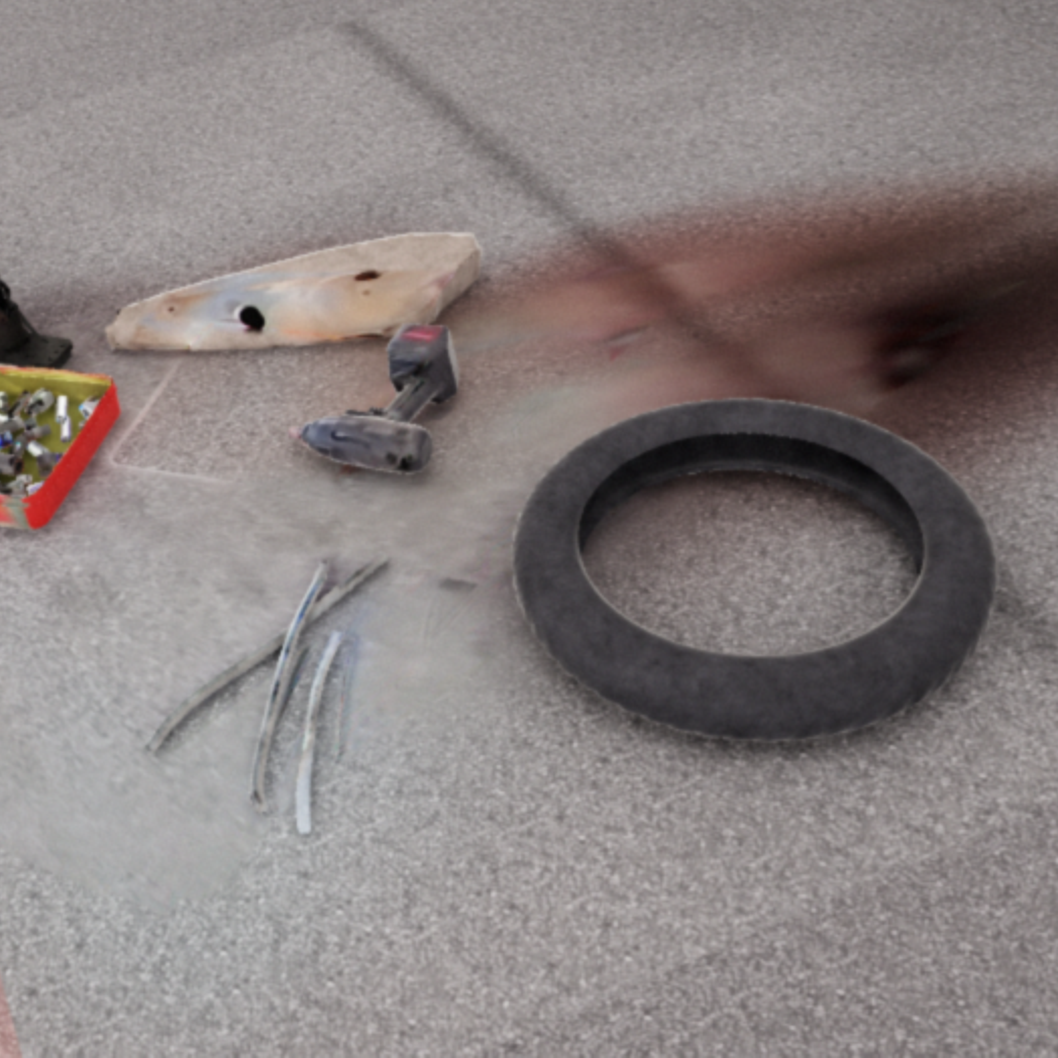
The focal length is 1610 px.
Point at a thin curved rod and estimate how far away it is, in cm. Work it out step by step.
Location: (150, 746)
Opposite edges: (145, 744), (290, 625)
Apparent size = √((290 - 145)² + (744 - 625)²) = 188 px
Physical size ≈ 22.9 cm
Distance from the camera = focal length · physical size / apparent size = 1610 · 22.9 / 188 = 196.1 cm
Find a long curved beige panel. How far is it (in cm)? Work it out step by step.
Location: (406, 271)
Opposite edges: (109, 342), (480, 268)
Apparent size = √((480 - 109)² + (342 - 268)²) = 378 px
Physical size ≈ 57.2 cm
Distance from the camera = focal length · physical size / apparent size = 1610 · 57.2 / 378 = 243.6 cm
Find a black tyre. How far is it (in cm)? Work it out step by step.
Location: (719, 701)
Opposite edges: (513, 569), (997, 569)
Apparent size = 997 - 513 = 484 px
Physical size ≈ 51.9 cm
Distance from the camera = focal length · physical size / apparent size = 1610 · 51.9 / 484 = 172.6 cm
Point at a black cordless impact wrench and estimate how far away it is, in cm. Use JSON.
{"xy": [420, 382], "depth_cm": 218.8}
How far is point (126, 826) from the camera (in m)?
1.721
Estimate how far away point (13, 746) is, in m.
1.835
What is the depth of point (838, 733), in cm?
169.1
